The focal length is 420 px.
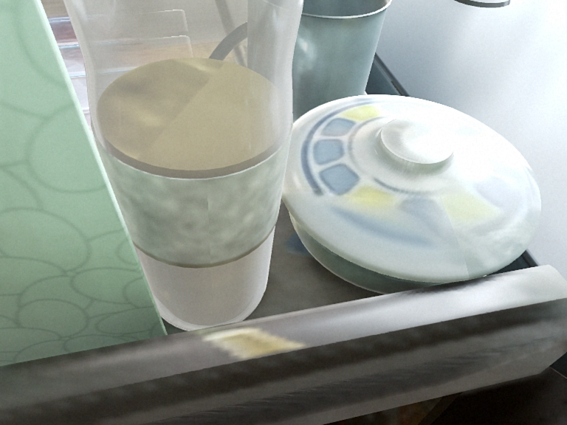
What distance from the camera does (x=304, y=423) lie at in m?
0.214

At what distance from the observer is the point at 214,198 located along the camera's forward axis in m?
0.153

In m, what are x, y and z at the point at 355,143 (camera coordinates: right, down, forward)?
(0.043, -0.041, 0.252)

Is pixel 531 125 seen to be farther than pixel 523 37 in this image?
No

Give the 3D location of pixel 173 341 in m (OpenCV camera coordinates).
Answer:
(-0.050, 0.058, 0.190)

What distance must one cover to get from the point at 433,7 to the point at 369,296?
44.1cm

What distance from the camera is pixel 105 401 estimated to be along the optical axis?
0.558 feet

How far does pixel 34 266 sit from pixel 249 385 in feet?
0.312

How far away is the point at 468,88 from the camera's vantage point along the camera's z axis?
1.352ft

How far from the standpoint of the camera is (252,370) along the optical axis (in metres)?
0.181

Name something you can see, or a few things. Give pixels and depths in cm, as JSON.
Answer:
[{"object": "patterned bowl lid", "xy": [401, 191], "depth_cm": 22.9}]

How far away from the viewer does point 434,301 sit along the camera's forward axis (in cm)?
20.8

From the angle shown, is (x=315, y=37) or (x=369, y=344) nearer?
(x=369, y=344)

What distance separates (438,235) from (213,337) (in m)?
0.124

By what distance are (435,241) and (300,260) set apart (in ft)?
0.316

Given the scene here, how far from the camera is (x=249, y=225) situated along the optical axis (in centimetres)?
17.6

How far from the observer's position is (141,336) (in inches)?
8.45

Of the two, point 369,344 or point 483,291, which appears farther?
point 483,291
